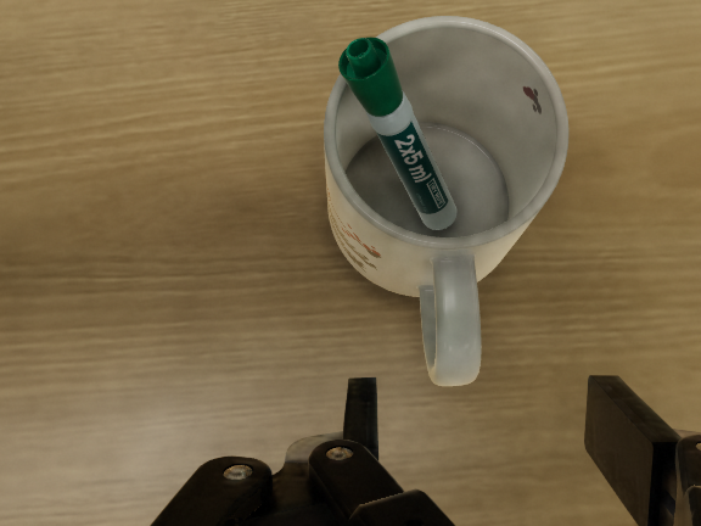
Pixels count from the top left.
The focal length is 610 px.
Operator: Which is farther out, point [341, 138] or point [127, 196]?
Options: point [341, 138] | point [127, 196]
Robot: point [127, 196]
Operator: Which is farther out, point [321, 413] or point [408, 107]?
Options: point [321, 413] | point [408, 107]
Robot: point [321, 413]
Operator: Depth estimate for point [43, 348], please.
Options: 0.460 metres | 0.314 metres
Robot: 0.314 metres
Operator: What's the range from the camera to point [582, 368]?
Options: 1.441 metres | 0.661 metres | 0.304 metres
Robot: 0.304 metres
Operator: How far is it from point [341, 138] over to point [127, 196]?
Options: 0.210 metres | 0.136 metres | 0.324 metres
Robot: 0.136 metres
